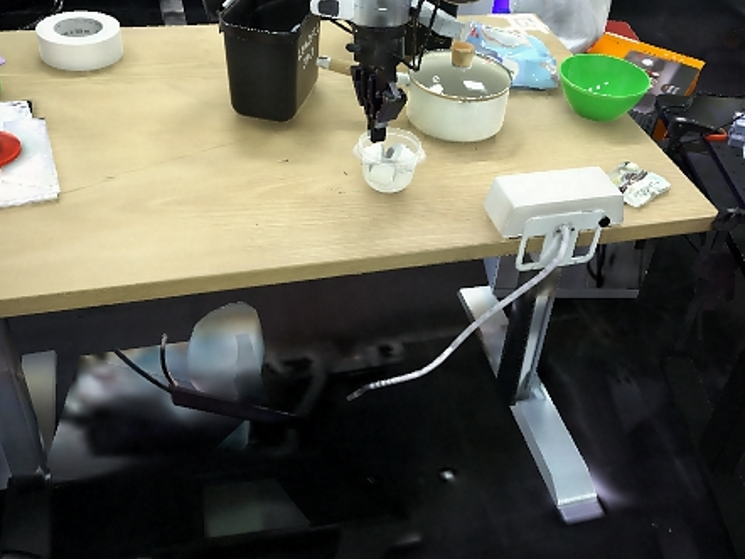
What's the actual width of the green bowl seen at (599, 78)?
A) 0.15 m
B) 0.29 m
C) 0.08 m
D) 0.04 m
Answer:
A) 0.15 m
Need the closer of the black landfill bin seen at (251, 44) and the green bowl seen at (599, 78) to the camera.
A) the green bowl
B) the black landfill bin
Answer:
B) the black landfill bin
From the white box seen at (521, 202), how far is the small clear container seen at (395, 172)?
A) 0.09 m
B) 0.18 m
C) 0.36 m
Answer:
B) 0.18 m
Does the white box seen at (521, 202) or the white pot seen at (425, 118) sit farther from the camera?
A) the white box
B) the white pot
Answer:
B) the white pot
